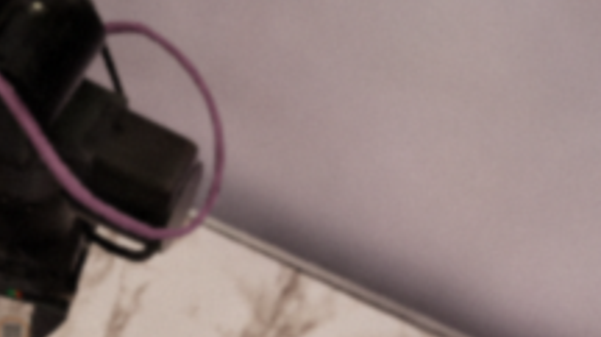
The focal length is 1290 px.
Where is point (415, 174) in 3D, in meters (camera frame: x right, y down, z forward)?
(0.098, 0.005, 1.120)

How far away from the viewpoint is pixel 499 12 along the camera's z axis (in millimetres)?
952

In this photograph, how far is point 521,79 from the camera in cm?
99.4

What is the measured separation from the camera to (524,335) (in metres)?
1.238

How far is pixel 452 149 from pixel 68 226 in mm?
394

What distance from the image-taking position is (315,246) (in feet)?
4.111

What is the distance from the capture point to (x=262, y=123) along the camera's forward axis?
1143mm

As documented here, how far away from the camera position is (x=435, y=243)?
1.182 m

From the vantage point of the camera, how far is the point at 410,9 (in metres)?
0.981

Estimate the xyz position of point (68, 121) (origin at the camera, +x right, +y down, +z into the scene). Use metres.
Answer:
(-0.127, -0.026, 0.699)

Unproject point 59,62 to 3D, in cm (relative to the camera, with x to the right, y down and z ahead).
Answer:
(-12.4, -5.4, 65.9)

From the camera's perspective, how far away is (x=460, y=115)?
1047 millimetres

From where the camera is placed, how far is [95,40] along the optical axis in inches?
26.95

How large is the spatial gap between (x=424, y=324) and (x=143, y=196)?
0.581 metres
